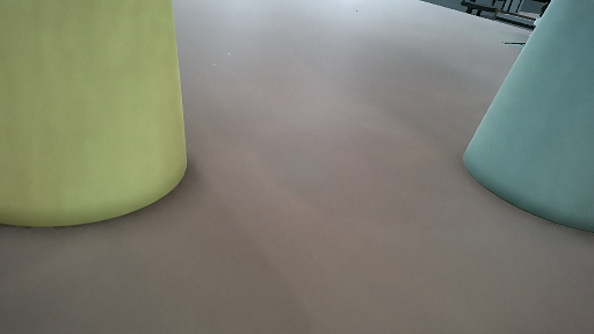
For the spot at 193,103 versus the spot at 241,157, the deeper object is the spot at 193,103.
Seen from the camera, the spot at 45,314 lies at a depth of 3.6 inches.
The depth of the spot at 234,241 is 4.9 inches.
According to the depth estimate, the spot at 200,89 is 9.1 inches from the camera.
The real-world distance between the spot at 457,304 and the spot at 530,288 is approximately 1.2 inches.
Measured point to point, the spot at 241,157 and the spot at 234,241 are 2.1 inches apart.
